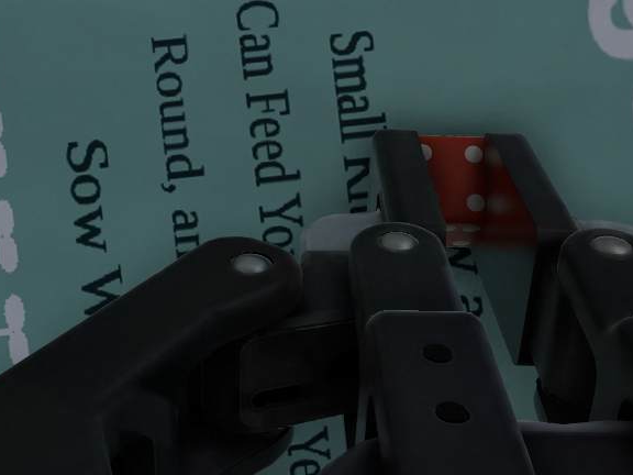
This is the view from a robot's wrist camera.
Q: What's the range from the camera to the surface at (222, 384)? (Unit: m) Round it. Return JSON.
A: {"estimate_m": 0.12}
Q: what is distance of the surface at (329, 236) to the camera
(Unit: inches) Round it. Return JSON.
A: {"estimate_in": 5}
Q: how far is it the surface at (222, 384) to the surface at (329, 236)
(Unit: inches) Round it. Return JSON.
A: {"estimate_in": 1}
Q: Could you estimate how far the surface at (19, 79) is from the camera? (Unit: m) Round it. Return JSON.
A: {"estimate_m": 0.18}
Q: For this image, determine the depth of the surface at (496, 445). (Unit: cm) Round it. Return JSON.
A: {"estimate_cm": 9}
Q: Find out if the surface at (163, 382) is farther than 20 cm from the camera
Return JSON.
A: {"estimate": false}
